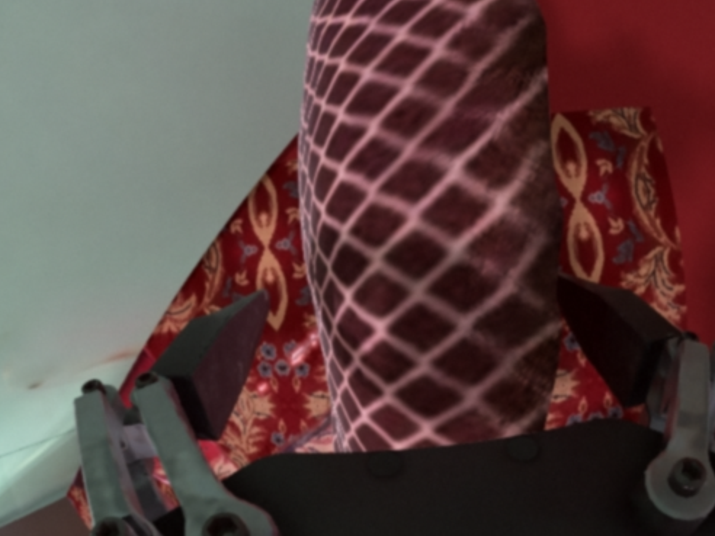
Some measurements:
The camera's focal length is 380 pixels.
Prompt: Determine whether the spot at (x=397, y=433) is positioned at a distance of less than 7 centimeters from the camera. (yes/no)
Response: no

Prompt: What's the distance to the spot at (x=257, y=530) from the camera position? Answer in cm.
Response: 3.2 centimeters

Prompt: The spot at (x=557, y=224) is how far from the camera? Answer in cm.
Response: 7.1 centimeters

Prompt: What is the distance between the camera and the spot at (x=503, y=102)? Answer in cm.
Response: 7.5 centimeters

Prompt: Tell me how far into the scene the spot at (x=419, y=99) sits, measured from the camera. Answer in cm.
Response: 8.8 centimeters

